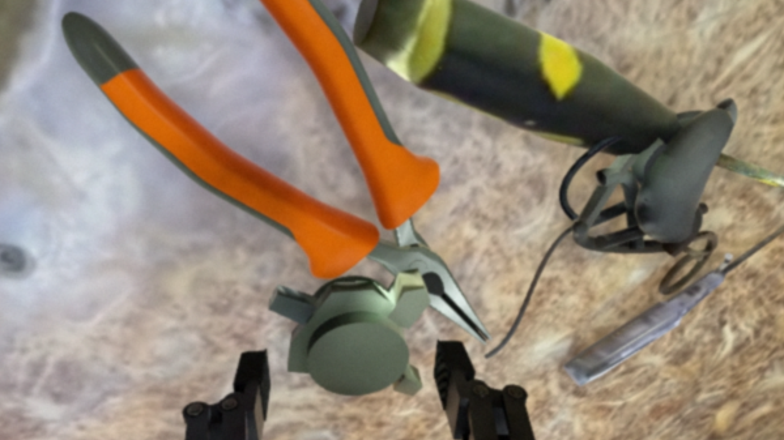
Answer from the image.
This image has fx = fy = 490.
Q: what's the side-to-side gap from the fingers to the translucent screwdriver located at (618, 346)
Answer in a sentence.
A: Measured left/right from the fingertips, the translucent screwdriver located at (618, 346) sits 13.0cm to the right.
Q: What lateral offset separates the spot at (622, 118) from the gripper's fingertips? Answer in a sentence.
A: Measured sideways from the fingers, the position of the spot at (622, 118) is 8.8cm to the right.
Q: How far ahead along the tool axis is the spot at (537, 132) from the TCP? Answer in a sentence.
A: Along the tool axis, the spot at (537, 132) sits beyond the tool tip by 2.1cm.
Q: What move in the plane at right angles to the fingers makes the tool tip face the spot at (537, 132) head-on? Answer in a sentence.
A: Pointing the fingers straight at the spot at (537, 132) calls for a shift of 6.1cm to the right and 7.4cm up.
